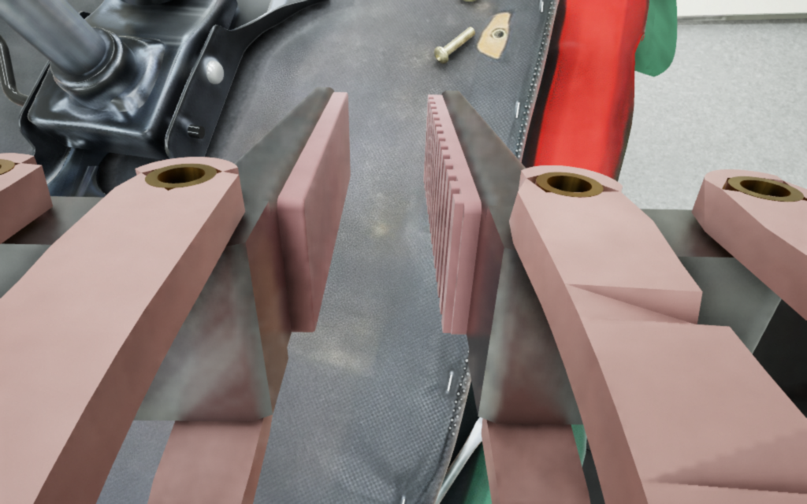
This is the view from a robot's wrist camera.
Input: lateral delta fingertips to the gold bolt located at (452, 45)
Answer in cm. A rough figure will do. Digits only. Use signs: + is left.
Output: -4
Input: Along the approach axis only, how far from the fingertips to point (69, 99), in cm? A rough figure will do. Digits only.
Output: 17
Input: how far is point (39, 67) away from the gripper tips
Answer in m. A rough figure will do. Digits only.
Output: 0.36
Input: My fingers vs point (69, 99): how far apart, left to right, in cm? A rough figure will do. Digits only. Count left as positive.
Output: 18
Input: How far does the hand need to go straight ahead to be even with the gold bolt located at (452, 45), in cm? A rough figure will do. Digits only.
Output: 22
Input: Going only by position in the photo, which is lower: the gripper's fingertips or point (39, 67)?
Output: the gripper's fingertips
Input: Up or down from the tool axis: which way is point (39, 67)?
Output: down
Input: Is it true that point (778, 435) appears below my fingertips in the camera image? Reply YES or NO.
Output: YES
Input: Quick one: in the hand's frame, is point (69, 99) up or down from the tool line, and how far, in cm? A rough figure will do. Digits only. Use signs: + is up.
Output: -3
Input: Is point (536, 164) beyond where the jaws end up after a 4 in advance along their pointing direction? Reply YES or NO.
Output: YES
